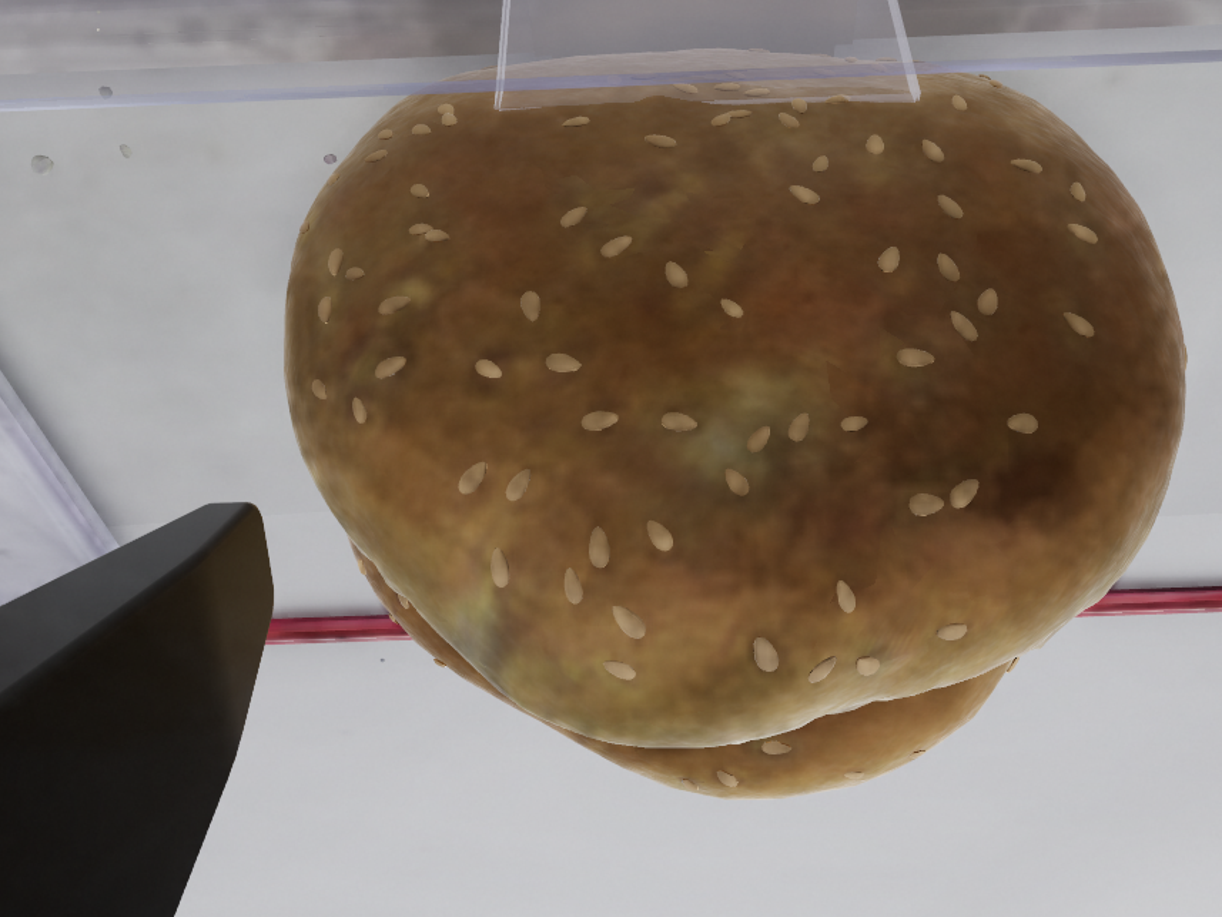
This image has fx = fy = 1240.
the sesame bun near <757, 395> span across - 8 centimetres.
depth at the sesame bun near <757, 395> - 10 centimetres.
